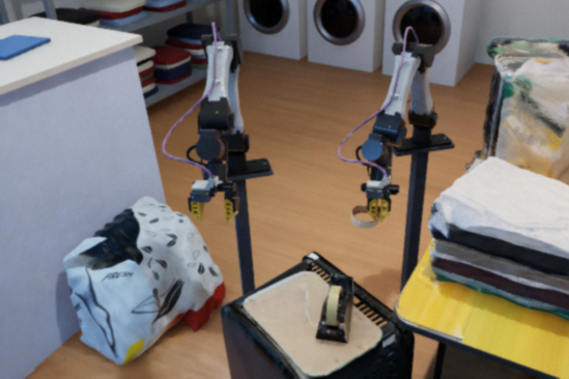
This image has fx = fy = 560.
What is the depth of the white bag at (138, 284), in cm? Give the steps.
Real size: about 44.4 cm
Edges: (105, 223), (164, 331)
Apparent size = sqrt((164 - 105)^2 + (331 - 223)^2) = 123 px
Distance = focal length * real size / apparent size = 560 * 44.4 / 123 = 202.1 cm
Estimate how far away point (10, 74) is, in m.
1.657
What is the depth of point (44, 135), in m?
1.777
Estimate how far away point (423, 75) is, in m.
1.608
